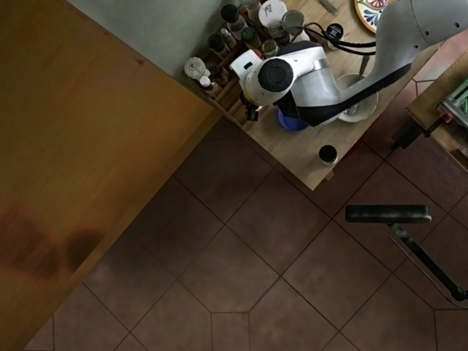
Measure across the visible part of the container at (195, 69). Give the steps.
True span ≈ 6.0 cm
Endpoints: (187, 75), (204, 64)
Span in pixels = sqrt((204 - 187)^2 + (75 - 64)^2) = 20 px
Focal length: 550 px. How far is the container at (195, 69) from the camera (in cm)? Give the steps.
Distance = focal length * true span / span in pixels = 550 * 6.0 / 20 = 165.0 cm
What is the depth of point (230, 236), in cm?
264.1
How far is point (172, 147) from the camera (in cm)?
273.6
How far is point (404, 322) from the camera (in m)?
2.44
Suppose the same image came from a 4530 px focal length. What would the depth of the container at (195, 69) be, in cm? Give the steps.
Distance = focal length * true span / span in pixels = 4530 * 6.0 / 20 = 1359.0 cm
